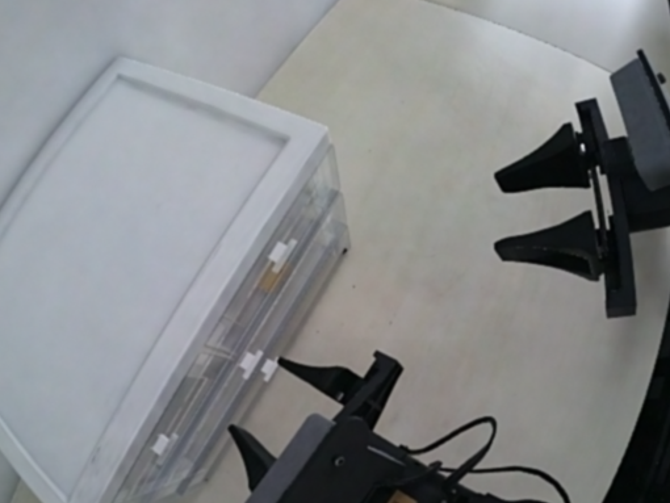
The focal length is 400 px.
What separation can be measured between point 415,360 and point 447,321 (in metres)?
0.059

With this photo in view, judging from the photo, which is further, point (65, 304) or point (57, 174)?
point (57, 174)

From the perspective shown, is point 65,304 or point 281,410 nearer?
point 65,304

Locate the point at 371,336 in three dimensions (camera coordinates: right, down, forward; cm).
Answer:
(4.1, 9.8, 45.0)

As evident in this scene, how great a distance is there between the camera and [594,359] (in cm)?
40.9

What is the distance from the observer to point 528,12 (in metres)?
0.611

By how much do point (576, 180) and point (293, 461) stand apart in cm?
26.3

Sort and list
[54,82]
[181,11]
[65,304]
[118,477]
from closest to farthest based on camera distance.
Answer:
[118,477] < [65,304] < [54,82] < [181,11]

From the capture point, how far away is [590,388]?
398 mm

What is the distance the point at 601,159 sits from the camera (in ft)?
0.738

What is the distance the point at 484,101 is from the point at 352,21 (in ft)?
0.921

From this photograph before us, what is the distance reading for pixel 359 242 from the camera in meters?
0.490

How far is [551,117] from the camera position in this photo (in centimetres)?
52.6

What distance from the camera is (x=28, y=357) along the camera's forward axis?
234 millimetres

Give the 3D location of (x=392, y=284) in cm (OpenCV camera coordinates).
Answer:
(6.7, 3.9, 46.8)

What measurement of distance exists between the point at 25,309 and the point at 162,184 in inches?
6.07

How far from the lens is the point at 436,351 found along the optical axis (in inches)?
17.20
